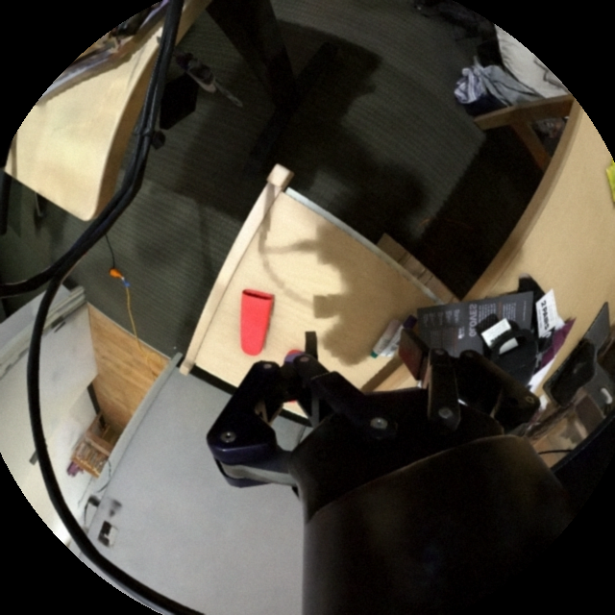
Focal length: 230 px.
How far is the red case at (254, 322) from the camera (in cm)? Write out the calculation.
Real size ≈ 4.0 cm
Opposite edges: (240, 320), (267, 325)
Size in pixels = √((267 - 240)² + (325 - 320)²) = 27 px
Distance from the camera = focal length × real size / size in pixels = 230 × 4.0 / 27 = 34.1 cm
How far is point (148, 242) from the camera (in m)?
0.977
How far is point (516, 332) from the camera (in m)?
0.176
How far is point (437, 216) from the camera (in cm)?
85.7
